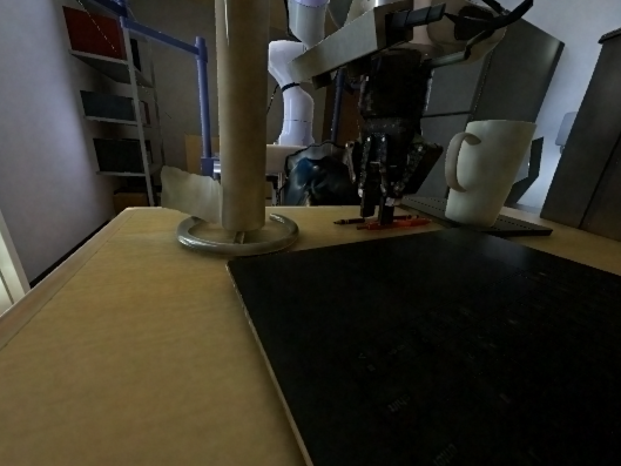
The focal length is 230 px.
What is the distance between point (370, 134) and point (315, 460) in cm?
29.4

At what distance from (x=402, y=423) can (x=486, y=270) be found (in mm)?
182

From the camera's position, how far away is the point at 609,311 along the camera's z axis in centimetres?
15.7

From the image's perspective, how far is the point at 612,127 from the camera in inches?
16.11

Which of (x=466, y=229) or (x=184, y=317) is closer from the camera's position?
(x=184, y=317)

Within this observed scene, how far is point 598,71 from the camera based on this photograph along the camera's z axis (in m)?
0.435

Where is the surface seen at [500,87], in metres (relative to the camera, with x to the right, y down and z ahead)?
(1.161, -0.881, 1.363)

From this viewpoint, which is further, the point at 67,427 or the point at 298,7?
the point at 298,7

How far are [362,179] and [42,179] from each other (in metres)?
1.907

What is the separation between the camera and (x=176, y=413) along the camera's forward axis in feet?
0.303

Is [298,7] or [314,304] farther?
[298,7]

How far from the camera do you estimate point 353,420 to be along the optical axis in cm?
8.1

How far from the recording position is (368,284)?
0.166m

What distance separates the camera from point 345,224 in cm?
34.8

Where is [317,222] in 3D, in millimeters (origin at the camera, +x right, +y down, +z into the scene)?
(13, -16, 347)

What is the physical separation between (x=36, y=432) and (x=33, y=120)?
1988 mm

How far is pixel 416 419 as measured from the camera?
0.269ft

